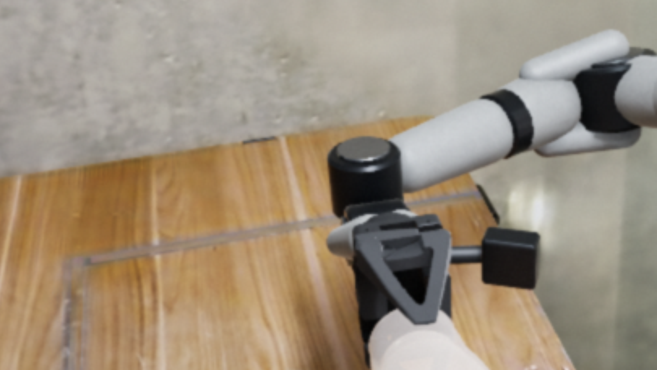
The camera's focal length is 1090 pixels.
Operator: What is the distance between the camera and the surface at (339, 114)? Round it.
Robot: About 1.5 metres from the camera.
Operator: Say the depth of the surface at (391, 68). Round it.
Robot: 1.5 metres, roughly.
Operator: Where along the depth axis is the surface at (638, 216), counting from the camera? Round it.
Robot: Approximately 1.7 metres.
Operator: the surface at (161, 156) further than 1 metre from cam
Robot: yes
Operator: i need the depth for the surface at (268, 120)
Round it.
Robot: It's 1.5 metres away.
